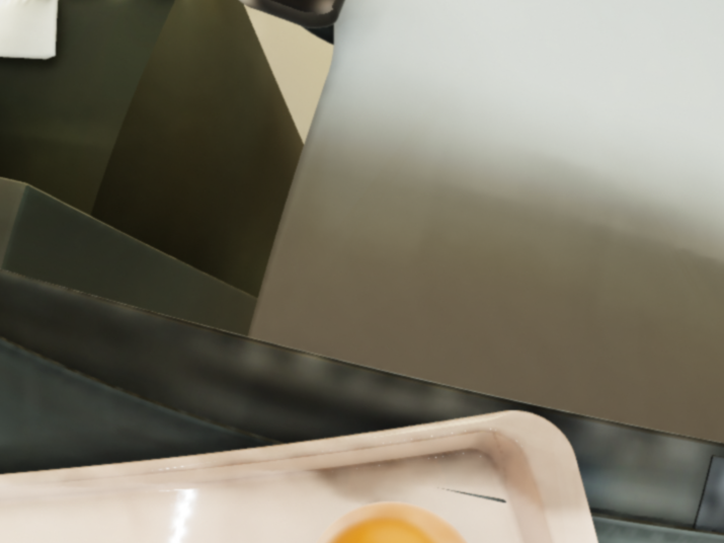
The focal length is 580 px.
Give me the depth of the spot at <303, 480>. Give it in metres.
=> Approximately 0.150 metres.
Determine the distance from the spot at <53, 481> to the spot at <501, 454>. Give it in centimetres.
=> I get 12.7 centimetres.
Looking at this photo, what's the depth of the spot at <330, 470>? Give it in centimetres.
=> Maybe 15.0 centimetres.
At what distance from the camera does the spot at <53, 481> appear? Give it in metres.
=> Its depth is about 0.143 metres.
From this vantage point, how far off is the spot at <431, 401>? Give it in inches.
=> Looks like 6.1 inches.
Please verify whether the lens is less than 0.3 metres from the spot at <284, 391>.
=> yes
